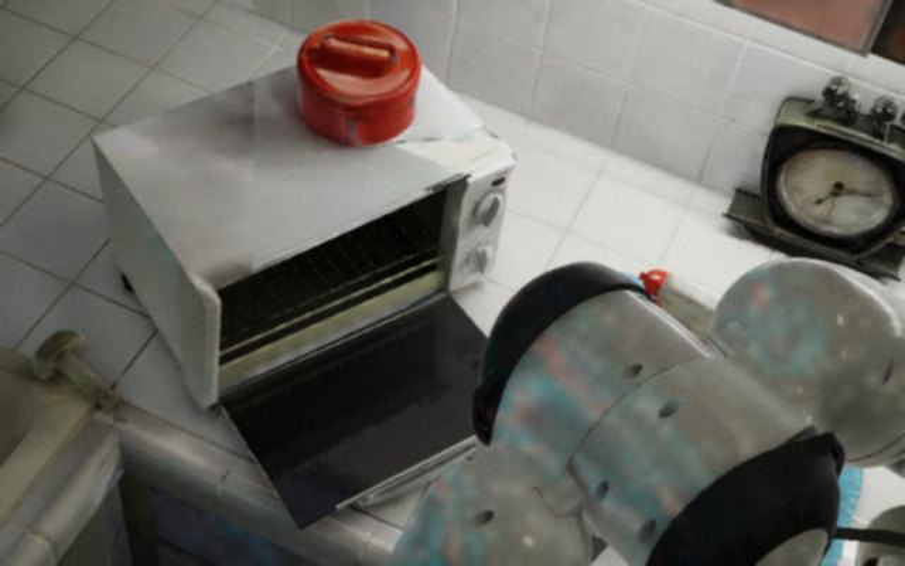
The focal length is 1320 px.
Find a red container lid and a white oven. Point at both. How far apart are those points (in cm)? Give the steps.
Red container lid: pixel (371, 54), depth ≈ 126.4 cm
White oven: pixel (208, 205), depth ≈ 122.2 cm
Difference across the image ≈ 20.9 cm
Depth difference = 126.4 - 122.2 = 4.2 cm
Total distance = √(difference across the image² + depth difference²) = √(20.9² + 4.2²) = 21.3 cm
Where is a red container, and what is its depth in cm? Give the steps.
Pixel: (399, 109)
Edge pixels: (298, 105), (415, 109)
Span in the image = √((415 - 298)² + (109 - 105)²) = 117 px
Real span ≈ 11.5 cm
Distance from the camera = focal length × real span / span in the image = 1320 × 11.5 / 117 = 129.7 cm
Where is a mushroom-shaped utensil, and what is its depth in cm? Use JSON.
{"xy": [47, 362], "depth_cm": 127.6}
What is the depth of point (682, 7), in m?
1.426
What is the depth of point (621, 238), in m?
1.522
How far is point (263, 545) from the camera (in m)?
1.335
